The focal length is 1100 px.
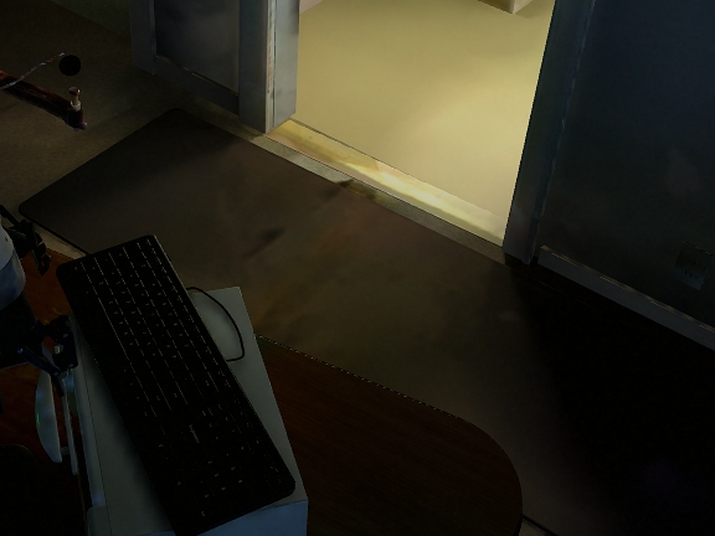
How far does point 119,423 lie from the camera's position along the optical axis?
1262mm

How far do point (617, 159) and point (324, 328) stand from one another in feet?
2.745

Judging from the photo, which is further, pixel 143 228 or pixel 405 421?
pixel 143 228

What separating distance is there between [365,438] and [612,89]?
4.542ft

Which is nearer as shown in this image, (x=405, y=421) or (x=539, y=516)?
(x=405, y=421)

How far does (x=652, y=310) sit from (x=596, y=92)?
61.1cm

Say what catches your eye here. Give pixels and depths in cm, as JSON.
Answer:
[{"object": "black keyboard", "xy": [152, 348], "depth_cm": 132.0}]

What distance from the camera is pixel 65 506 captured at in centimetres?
141.5

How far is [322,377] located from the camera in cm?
160.8

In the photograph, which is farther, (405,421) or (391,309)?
(391,309)

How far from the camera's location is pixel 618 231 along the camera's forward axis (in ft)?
9.190

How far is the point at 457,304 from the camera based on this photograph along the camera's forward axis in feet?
9.301

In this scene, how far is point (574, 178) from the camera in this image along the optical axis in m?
2.796

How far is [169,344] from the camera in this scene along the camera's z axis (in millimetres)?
1323

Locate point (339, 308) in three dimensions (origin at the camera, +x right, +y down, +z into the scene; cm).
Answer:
(-4.6, 10.3, 279.5)

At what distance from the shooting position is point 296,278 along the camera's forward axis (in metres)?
2.867

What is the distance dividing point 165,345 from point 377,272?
63.45 inches

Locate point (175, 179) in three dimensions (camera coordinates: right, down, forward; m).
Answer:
(-0.518, -0.253, 3.140)
